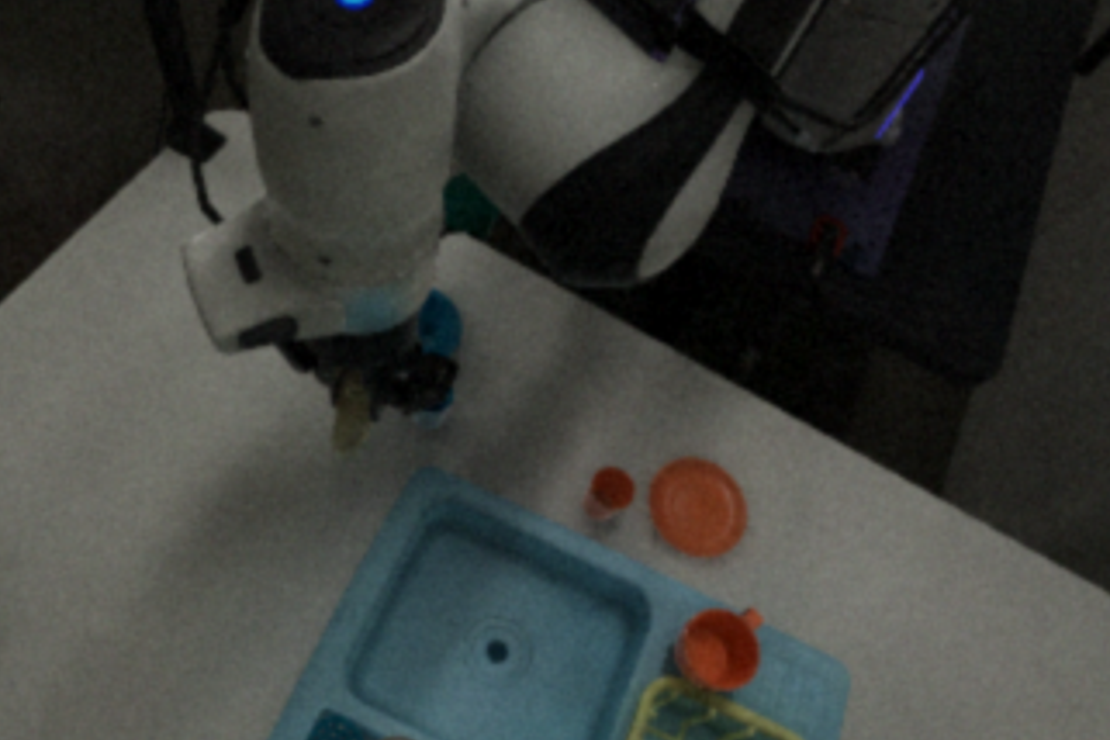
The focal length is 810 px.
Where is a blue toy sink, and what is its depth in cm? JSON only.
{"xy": [444, 561], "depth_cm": 69.4}
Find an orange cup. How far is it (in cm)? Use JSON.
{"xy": [707, 641], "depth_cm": 63.2}
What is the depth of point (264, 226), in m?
0.41
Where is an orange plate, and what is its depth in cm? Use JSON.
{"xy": [710, 503], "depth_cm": 79.3}
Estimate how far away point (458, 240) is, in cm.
88.8
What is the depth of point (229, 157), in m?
0.89
